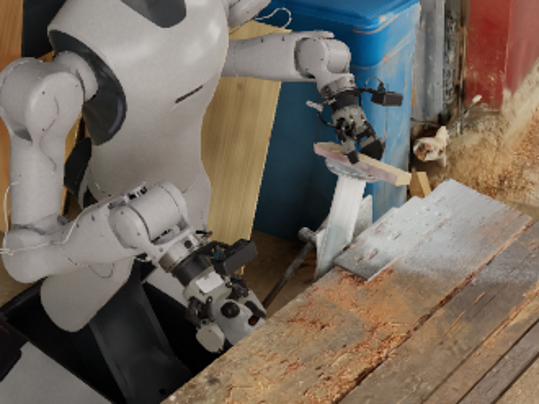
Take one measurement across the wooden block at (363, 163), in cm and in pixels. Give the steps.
Physical size ≈ 22.3 cm
Opposite edges: (314, 144), (409, 182)
Size in the image = sqrt((409 - 314)^2 + (182 - 144)^2) = 102 px
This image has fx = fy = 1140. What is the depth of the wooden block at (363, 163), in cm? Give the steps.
Distance from the camera = focal length * physical size / size in the image = 1140 * 22.3 / 102 = 249.2 cm
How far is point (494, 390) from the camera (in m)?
2.073
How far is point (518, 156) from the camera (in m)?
3.894
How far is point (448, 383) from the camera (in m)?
2.093
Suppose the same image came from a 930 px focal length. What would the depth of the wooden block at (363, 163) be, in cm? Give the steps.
Distance from the camera = focal length * physical size / size in the image = 930 * 22.3 / 102 = 203.3 cm
